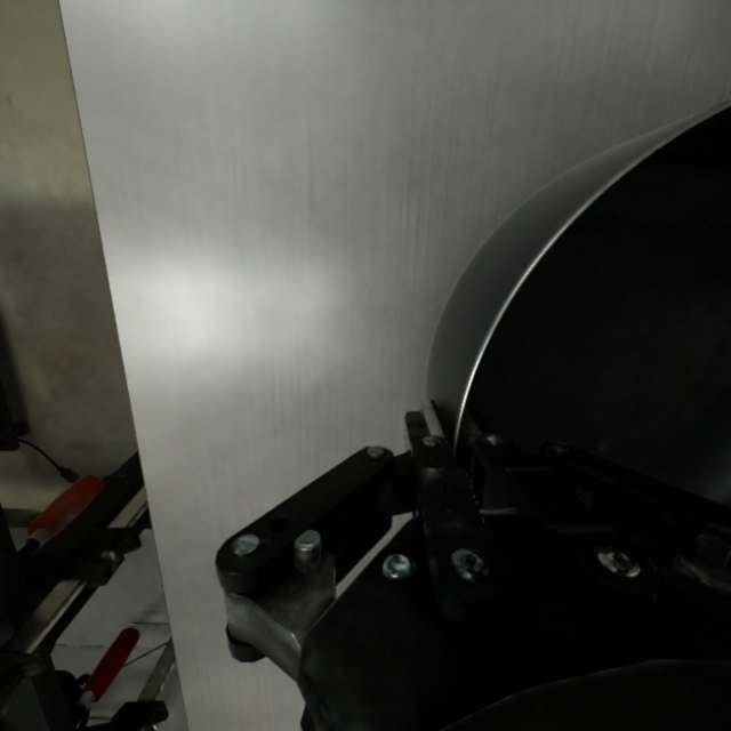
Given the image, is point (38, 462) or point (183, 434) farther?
point (38, 462)

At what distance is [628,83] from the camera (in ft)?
0.645

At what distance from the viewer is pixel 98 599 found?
102.0cm

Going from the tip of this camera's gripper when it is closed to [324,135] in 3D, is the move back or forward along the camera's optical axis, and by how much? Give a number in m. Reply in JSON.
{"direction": "forward", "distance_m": 0.036}

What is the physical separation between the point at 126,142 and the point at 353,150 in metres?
0.122

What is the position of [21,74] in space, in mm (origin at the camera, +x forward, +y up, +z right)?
(984, 740, -877)

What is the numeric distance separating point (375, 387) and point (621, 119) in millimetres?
197

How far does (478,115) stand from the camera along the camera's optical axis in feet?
0.662

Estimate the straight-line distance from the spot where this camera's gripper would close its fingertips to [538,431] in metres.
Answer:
0.116

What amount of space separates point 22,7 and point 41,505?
1472mm

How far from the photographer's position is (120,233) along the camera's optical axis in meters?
0.222

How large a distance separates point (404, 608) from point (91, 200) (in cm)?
135.6

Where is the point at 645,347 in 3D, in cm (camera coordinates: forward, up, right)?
(23.4, 1.1, 17.0)

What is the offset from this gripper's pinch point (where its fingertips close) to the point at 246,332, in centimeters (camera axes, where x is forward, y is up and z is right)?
(6.9, 4.3, -10.5)

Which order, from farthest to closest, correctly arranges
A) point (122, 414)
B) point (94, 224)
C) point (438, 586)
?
point (122, 414), point (94, 224), point (438, 586)

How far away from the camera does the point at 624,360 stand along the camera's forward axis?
0.236 m

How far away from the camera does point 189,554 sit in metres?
0.290

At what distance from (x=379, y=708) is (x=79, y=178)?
1387 mm

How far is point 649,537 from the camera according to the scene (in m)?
0.096

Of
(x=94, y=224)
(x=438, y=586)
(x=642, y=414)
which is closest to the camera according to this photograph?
(x=438, y=586)

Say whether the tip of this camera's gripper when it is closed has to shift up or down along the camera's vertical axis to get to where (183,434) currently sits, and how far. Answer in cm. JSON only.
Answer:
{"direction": "down", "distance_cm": 2.3}

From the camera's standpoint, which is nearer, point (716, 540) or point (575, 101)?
point (716, 540)

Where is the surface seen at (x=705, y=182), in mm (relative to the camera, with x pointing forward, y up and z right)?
(201, 95, 176)

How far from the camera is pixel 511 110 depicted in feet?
0.659

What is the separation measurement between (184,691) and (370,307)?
36.9cm

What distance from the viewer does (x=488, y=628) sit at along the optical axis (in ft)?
0.204
